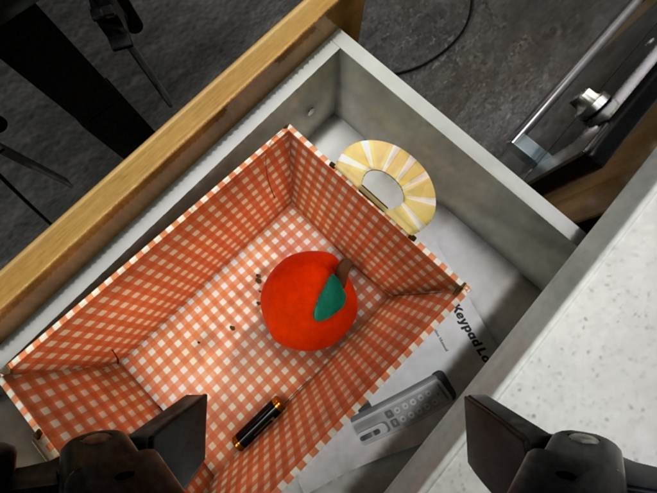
- In the picture from the camera on the wrist, what's the up/down difference between the red plush toy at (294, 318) and the gripper's direction line (centimetres)? Leave out the unit. Count down as positive.
= -2.6
- How far are the pincers' tips from the battery (centimetres)? Leave out the unit.
= 19.6
- How far is the red plush toy from where the picture was taken (centimetres)? Leave out the unit.
= 25.4
- What is the remaining forward travel for the fingers to reach the spot at (528, 361) (centimetres)? Leave out the unit.
= 5.7
